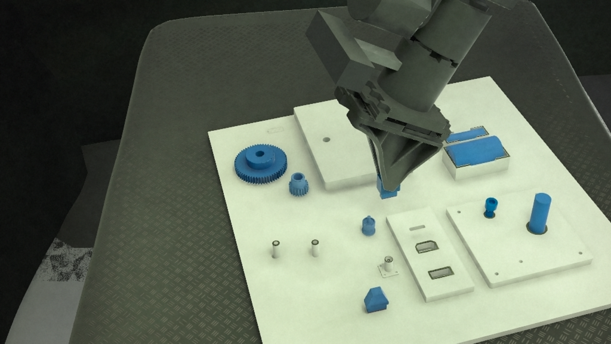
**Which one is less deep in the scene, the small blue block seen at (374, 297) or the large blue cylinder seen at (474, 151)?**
small blue block

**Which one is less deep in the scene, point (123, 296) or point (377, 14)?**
point (377, 14)

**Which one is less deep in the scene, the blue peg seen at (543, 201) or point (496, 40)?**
blue peg seen at (543, 201)

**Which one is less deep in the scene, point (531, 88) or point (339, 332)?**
point (339, 332)

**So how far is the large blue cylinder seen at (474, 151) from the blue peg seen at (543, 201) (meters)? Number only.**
0.118

